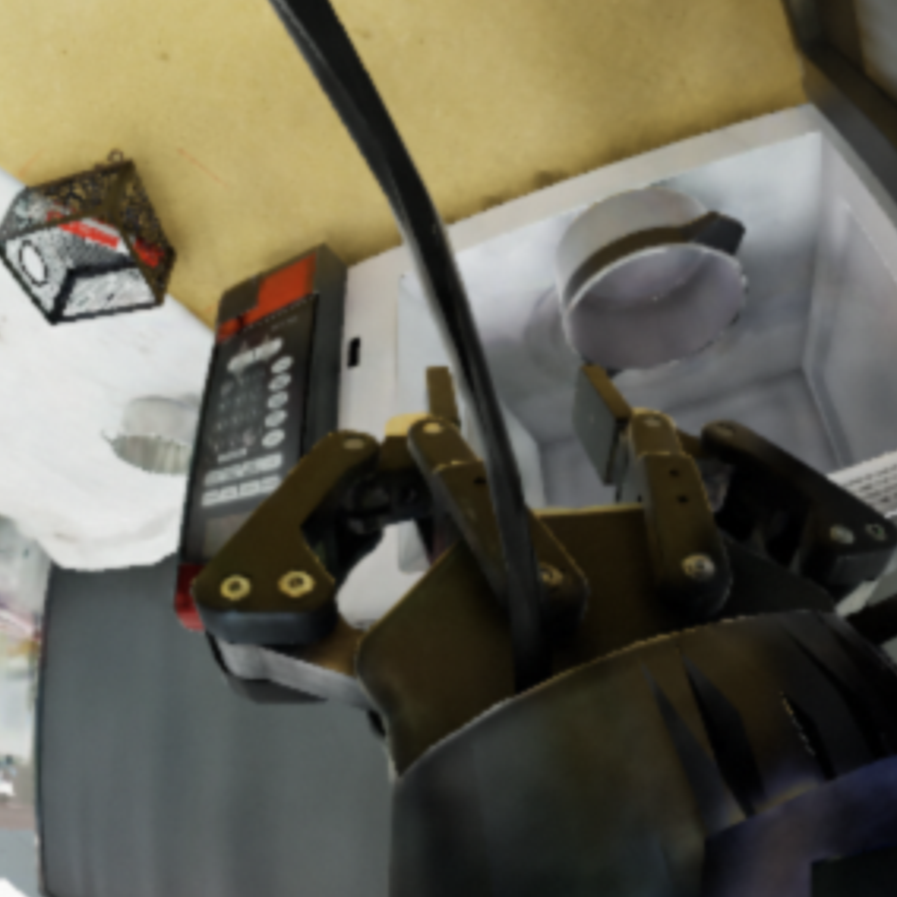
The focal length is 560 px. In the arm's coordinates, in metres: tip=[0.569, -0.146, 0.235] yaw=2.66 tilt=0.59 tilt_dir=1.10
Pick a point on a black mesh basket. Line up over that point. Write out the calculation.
Black mesh basket: at (121, 181)
Spot straight below the gripper: (458, 59)
Error right in the picture ≈ -0.227 m
Error up in the picture ≈ -0.056 m
Picture right, in the arm's axes = (cos(yaw), sin(yaw)) = (cos(2.66), sin(2.66)) = (-0.886, 0.463)
Picture up, in the arm's axes = (-sin(yaw), cos(yaw)) = (-0.463, -0.886)
Move = error right · picture right + error up · picture up = -0.227 · (-0.886, 0.463) + (-0.056) · (-0.463, -0.886) = (0.227, -0.055) m
Target = tip + move = (0.569, -0.146) + (0.227, -0.055) = (0.796, -0.201) m
Distance to move = √(0.227² + (-0.055)²) = 0.234 m
Lined up already (within 0.02 m)? 0.234 ≥ 0.02, so no
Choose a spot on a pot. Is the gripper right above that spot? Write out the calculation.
Pot: at (664, 304)
Spot straight below the gripper: (458, 59)
Error right in the picture ≈ 0.162 m
Error up in the picture ≈ -0.152 m
Picture right, in the arm's axes = (cos(yaw), sin(yaw)) = (cos(2.66), sin(2.66)) = (-0.886, 0.463)
Picture up, in the arm's axes = (-sin(yaw), cos(yaw)) = (-0.463, -0.886)
Move = error right · picture right + error up · picture up = 0.162 · (-0.886, 0.463) + (-0.152) · (-0.463, -0.886) = (-0.073, 0.210) m
Target = tip + move = (0.569, -0.146) + (-0.073, 0.210) = (0.496, 0.064) m
Distance to move = √((-0.073)² + 0.210²) = 0.222 m
Lined up (within 0.02 m)? 0.222 ≥ 0.02, so no
